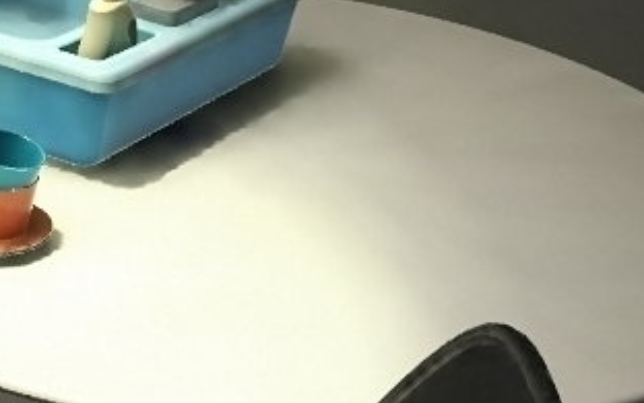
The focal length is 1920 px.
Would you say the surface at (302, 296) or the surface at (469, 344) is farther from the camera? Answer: That would be the surface at (302, 296).
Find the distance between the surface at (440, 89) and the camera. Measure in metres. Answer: 1.85 m or so.
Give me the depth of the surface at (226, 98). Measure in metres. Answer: It's 1.77 m away.
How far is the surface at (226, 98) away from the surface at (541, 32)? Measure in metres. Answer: Roughly 0.70 m in a straight line.
